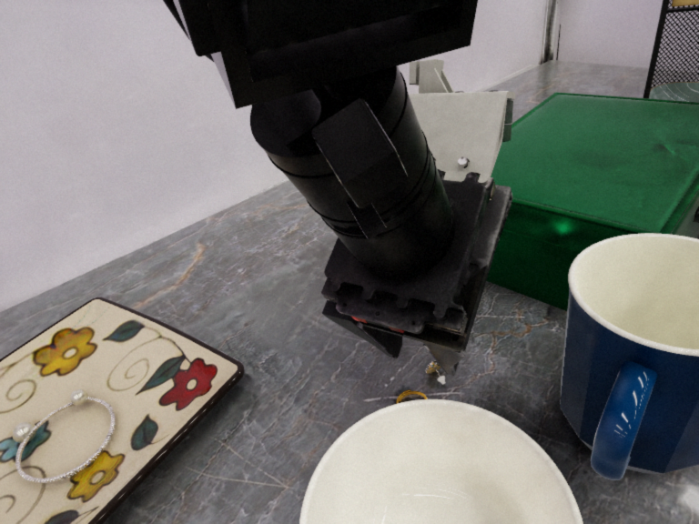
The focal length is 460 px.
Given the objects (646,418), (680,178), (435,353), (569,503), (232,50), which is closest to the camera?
(232,50)

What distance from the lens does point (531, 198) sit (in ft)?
1.112

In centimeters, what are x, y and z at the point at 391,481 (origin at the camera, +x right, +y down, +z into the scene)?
(2.4, 12.2, 25.6)

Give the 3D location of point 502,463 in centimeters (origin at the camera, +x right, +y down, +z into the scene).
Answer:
(7.7, 10.1, 23.1)

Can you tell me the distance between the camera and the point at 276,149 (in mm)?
159

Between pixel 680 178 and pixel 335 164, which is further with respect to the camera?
pixel 680 178

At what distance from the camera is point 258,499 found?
0.920 feet

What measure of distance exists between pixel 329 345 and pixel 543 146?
0.250m

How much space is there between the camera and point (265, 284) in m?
0.458

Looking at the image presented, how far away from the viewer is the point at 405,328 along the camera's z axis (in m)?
0.230

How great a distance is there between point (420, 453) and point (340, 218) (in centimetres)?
14.5

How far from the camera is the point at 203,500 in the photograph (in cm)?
28.6

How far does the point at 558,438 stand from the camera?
0.915 feet

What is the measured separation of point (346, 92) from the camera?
15.2 centimetres

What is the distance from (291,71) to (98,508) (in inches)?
10.83

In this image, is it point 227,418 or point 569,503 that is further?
point 227,418

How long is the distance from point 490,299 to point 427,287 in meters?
0.176
